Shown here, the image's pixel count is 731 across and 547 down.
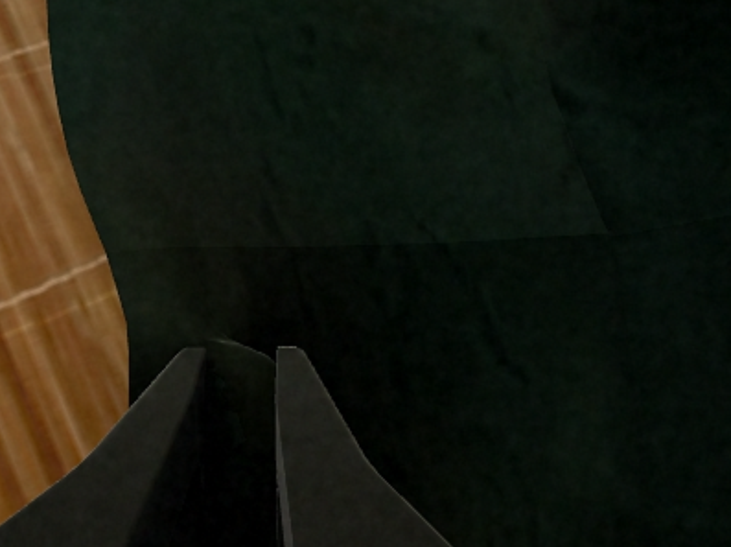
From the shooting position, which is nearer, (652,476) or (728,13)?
(652,476)

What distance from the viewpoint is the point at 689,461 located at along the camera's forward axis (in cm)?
22.3

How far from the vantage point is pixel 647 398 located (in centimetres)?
22.0

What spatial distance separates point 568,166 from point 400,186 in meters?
0.06

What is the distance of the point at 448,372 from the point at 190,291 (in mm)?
70

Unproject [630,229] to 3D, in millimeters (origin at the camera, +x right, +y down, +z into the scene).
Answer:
(66, -11, 225)

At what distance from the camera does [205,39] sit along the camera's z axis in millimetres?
145

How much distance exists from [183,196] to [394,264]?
49mm

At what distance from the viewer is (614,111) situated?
23.4cm

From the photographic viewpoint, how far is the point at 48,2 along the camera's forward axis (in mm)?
130

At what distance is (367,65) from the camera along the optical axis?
176 millimetres

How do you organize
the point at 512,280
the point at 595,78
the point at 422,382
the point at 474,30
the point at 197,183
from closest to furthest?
the point at 197,183
the point at 422,382
the point at 512,280
the point at 474,30
the point at 595,78

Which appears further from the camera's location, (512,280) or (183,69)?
(512,280)

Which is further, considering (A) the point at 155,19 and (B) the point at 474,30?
(B) the point at 474,30

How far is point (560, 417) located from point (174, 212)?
0.11 metres

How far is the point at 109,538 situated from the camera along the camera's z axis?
6.3cm

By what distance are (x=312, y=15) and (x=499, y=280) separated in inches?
2.63

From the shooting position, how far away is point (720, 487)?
226 mm

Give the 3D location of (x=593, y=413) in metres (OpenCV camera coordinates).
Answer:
(0.052, 0.032, 0.204)

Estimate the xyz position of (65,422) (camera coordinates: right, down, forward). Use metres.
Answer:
(-0.070, 0.035, 0.199)

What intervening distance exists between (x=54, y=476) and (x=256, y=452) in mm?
112

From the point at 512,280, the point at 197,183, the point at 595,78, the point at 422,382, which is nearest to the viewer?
the point at 197,183

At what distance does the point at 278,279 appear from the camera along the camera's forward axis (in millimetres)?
135
